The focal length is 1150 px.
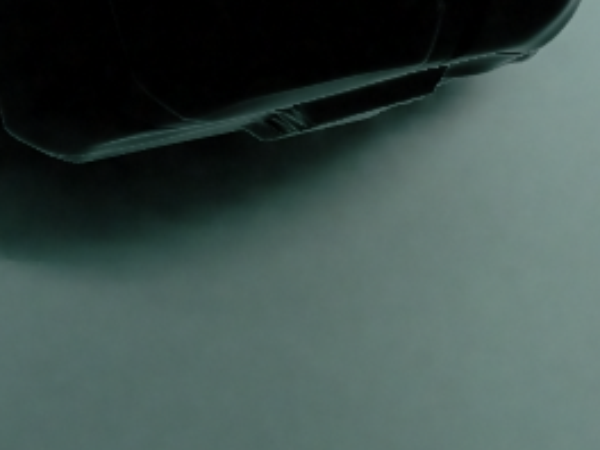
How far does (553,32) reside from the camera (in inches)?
6.04

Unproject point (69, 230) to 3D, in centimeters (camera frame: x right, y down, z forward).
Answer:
(-3.9, 0.1, 20.0)

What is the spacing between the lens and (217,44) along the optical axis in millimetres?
125

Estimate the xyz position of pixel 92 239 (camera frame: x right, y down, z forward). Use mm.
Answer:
(-35, 3, 201)

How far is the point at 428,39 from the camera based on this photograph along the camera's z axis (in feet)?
0.429

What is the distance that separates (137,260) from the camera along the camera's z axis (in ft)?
0.665

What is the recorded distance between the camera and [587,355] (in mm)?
226

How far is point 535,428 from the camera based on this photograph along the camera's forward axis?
0.223m

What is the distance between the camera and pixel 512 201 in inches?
8.74

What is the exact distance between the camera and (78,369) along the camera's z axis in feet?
0.655

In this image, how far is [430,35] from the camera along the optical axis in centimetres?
13.0

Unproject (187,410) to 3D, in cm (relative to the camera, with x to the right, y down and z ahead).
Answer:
(-2.0, 3.3, 20.5)
